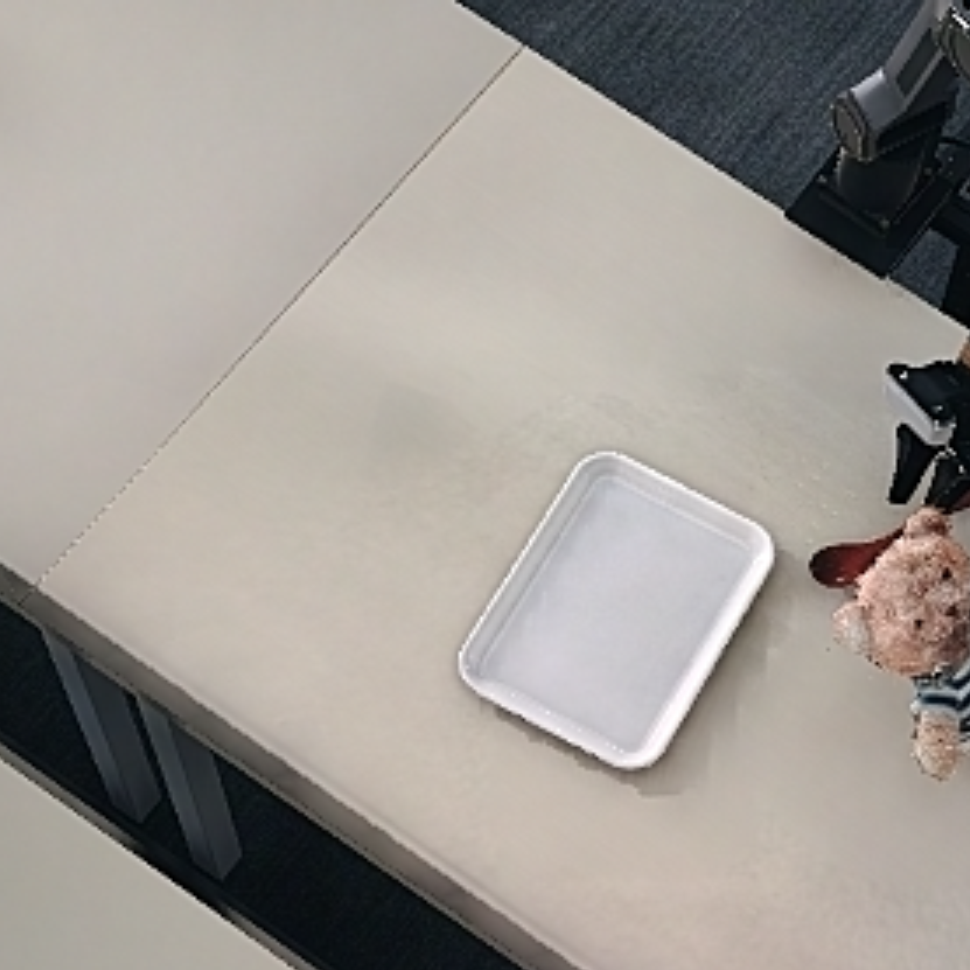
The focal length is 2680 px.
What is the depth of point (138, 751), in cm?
285.6
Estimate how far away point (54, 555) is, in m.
2.303
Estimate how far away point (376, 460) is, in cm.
236.1
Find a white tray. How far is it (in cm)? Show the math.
Position in the image: (621, 541)
Opposite edges: (522, 553), (714, 665)
Apparent span = √((714 − 522)² + (665 − 553)²) = 222 px
Physical span ≈ 19.5 cm
Distance from the camera = focal length × physical span / apparent span = 2680 × 19.5 / 222 = 235.4 cm
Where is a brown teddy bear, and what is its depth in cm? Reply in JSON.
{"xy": [926, 576], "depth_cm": 216.5}
